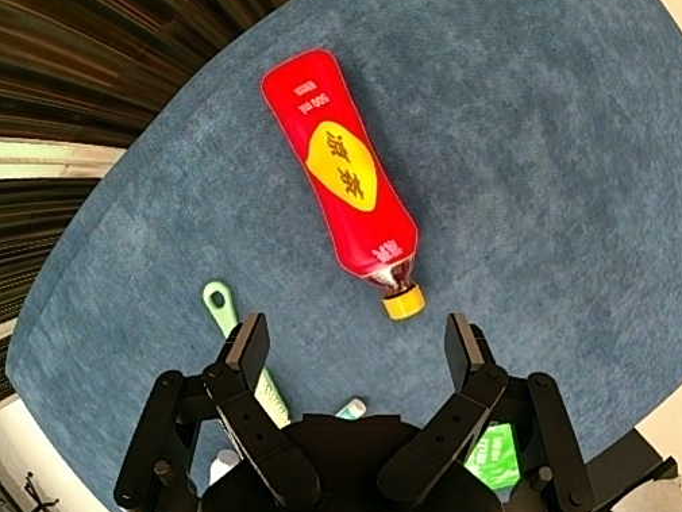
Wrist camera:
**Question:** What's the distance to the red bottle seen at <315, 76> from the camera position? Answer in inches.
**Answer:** approximately 9.1 inches

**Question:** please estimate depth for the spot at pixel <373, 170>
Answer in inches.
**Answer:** approximately 9.4 inches

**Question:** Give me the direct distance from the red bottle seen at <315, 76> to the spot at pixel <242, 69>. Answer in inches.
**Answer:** approximately 4.5 inches

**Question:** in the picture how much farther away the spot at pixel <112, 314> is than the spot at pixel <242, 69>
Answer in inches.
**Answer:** approximately 2.5 inches

